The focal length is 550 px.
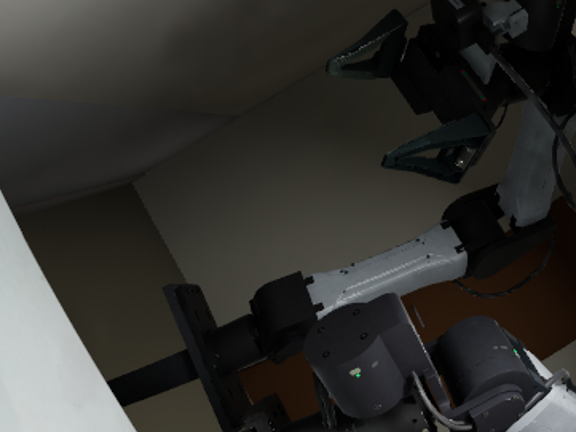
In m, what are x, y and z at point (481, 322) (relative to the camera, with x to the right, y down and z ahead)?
(0.148, 0.082, 0.397)

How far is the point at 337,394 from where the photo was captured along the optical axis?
35.4 centimetres

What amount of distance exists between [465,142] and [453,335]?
142 millimetres

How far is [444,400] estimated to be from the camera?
1.182 feet

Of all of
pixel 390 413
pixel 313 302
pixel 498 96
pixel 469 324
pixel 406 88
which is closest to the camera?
pixel 390 413

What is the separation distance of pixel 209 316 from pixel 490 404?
459mm

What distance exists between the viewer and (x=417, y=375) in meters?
0.358

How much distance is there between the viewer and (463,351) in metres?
0.380

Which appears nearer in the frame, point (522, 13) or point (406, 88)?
point (522, 13)

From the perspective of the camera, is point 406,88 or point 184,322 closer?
point 406,88

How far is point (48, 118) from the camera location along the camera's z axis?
0.882 meters

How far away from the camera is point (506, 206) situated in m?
0.657

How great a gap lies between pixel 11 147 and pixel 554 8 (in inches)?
35.56

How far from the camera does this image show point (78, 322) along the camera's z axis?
71.98 inches

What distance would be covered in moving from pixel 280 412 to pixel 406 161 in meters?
0.219

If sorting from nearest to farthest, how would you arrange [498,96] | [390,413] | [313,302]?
[390,413] → [498,96] → [313,302]

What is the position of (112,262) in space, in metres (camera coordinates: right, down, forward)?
(-0.751, 0.211, 2.289)

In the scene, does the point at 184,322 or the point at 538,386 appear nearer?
the point at 538,386

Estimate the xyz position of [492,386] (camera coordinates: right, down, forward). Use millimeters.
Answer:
(143, 118, 351)

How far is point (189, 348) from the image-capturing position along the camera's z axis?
0.668 metres

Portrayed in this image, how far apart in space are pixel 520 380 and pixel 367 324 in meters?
0.121

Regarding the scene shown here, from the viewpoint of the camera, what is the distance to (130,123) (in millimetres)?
1346

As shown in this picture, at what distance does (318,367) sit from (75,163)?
1.297 metres
